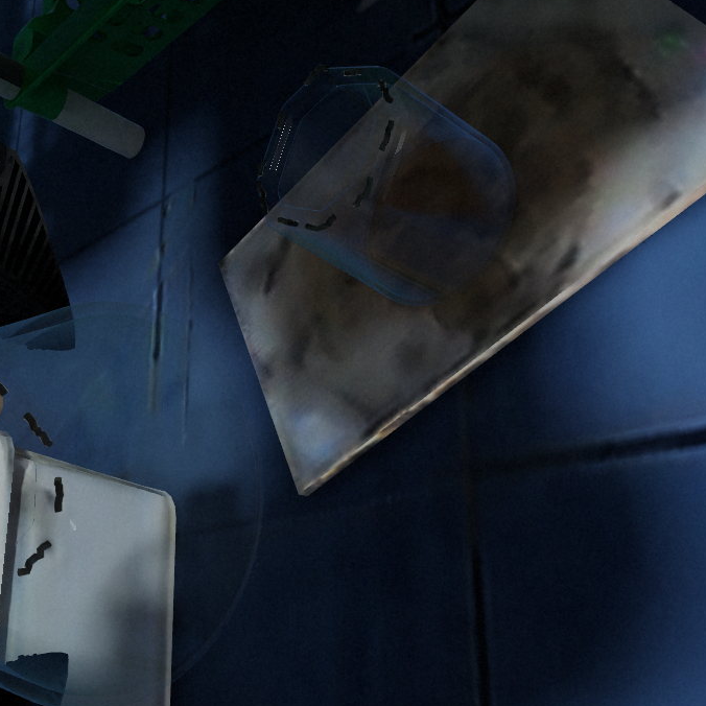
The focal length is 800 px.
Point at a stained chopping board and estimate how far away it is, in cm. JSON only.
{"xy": [526, 64], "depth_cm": 31.0}
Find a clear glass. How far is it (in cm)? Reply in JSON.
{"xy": [88, 520], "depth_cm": 20.4}
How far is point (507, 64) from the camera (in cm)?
31.7
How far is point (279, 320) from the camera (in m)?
0.37
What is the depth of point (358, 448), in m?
0.32
